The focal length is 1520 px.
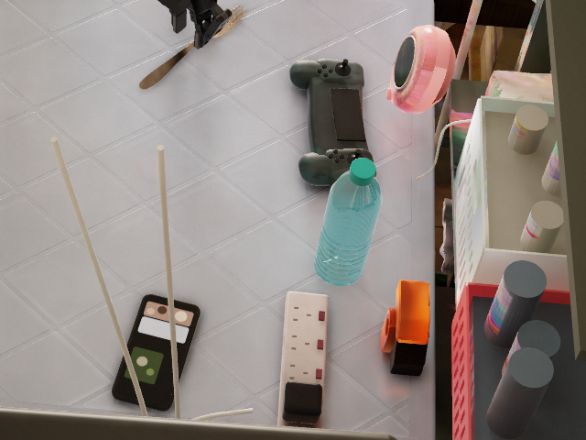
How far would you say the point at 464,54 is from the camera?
7.058ft

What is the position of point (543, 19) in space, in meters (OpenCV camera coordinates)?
(0.342, -0.273, 2.069)

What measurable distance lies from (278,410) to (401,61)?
1.778 ft

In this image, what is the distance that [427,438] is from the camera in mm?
1932

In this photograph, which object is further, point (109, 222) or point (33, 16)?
point (33, 16)

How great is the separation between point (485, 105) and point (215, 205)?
1.347ft

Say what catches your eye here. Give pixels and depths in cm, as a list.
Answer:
- black game controller (344, 103): 218.0 cm
- metal fork (169, 63): 221.8 cm
- socket strip (305, 330): 196.8 cm
- water bottle (341, 233): 193.0 cm

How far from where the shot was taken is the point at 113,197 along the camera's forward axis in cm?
208.5

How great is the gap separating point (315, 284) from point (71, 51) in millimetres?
518

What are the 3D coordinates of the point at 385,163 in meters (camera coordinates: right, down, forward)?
(0.133, -0.081, 2.168)

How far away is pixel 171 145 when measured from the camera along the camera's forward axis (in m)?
2.145

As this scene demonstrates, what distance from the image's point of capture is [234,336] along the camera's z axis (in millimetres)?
1984

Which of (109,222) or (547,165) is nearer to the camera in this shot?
(547,165)

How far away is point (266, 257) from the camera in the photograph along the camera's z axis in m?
2.058

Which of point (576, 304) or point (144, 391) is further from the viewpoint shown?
point (144, 391)

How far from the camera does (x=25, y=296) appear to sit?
1.983 metres

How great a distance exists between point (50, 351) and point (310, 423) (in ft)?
1.141

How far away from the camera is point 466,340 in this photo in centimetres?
179.7
